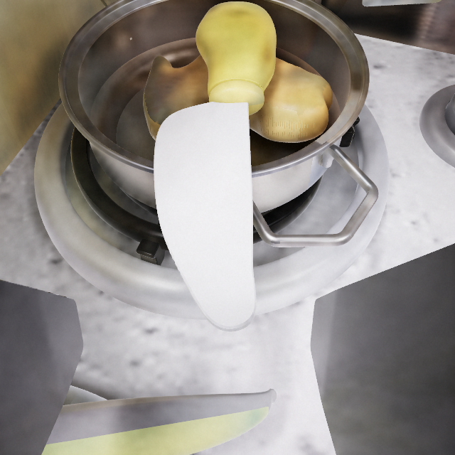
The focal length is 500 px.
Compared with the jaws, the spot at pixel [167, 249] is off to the left.
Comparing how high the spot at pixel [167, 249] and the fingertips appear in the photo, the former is higher.
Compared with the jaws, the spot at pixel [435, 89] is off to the right.
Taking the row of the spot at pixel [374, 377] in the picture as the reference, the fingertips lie above it.
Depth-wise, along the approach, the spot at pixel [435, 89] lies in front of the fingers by 15 centimetres.
